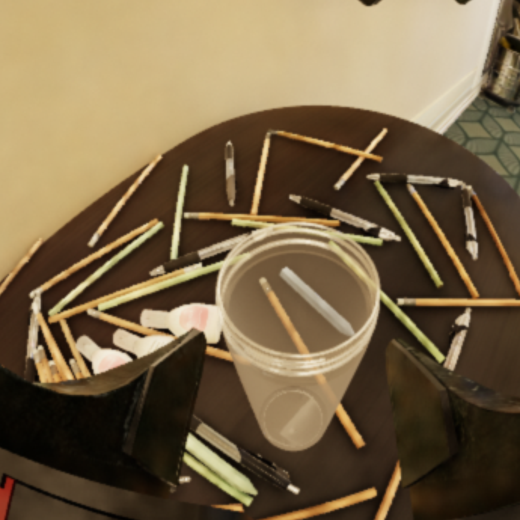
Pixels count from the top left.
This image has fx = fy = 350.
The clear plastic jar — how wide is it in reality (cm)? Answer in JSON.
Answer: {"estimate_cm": 5.3}
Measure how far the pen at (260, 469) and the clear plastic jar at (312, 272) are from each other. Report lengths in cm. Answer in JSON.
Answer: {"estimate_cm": 17.6}
